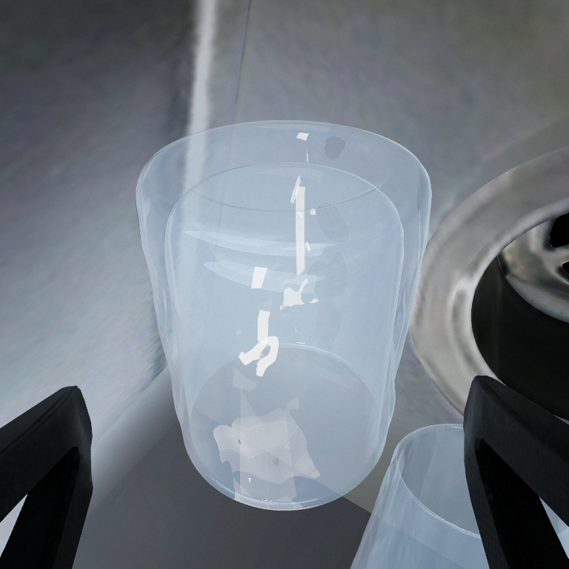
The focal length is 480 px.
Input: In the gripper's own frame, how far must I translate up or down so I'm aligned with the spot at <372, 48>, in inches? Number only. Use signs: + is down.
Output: -2.5
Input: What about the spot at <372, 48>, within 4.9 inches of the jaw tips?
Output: Yes
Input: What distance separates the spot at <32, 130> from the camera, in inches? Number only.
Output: 3.6
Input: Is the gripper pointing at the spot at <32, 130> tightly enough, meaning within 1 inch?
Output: No
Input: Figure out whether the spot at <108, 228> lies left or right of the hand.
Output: left
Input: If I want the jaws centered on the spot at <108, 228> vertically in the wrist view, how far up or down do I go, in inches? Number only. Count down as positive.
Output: -0.9
